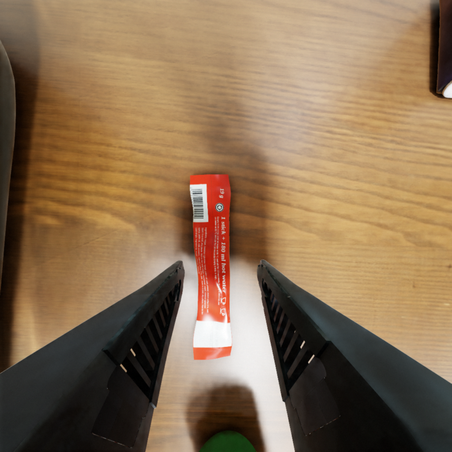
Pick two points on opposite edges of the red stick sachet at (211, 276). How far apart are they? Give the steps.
Real size ≈ 15.3 cm
Edges: (210, 174), (213, 359)
Size in pixels = √((213 - 210)² + (359 - 174)²) = 185 px
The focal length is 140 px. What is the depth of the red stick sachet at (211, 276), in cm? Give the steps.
Distance from the camera = focal length × real size / size in pixels = 140 × 15.3 / 185 = 11.6 cm
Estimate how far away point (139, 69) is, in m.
0.11
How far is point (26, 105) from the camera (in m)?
0.11
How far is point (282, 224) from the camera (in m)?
0.12
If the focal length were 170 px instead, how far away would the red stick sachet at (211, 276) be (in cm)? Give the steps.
Distance from the camera = focal length × real size / size in pixels = 170 × 15.3 / 185 = 14.1 cm
